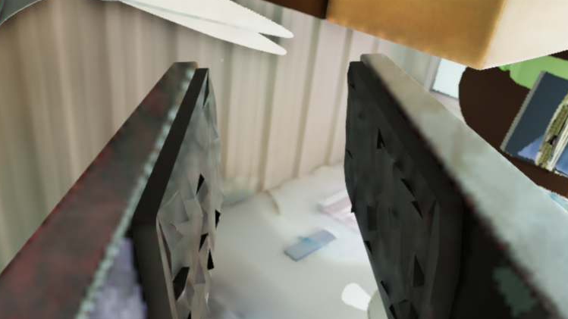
Q1. Out of pixel x=284, y=289 and pixel x=560, y=107, which one is the farther away?
A1. The farther one is pixel x=560, y=107.

Q2. Can you tell if the wooden slatted trivet seen at x=566, y=130 is more than 100 centimetres away from the camera? (yes/no)
A2. no

Q3. Compared to pixel x=64, y=142, how much farther from the lens is pixel x=288, y=138? [centimetres] No need to be exact.
A3. The gap is 10 centimetres.

Q4. Let me know the depth of pixel x=136, y=201. [centimetres] No need to be exact.
A4. It's roughly 4 centimetres from the lens.

Q5. Which object has the greater depth, pixel x=171, y=152 or pixel x=552, y=51?
A5. Pixel x=552, y=51 is farther.

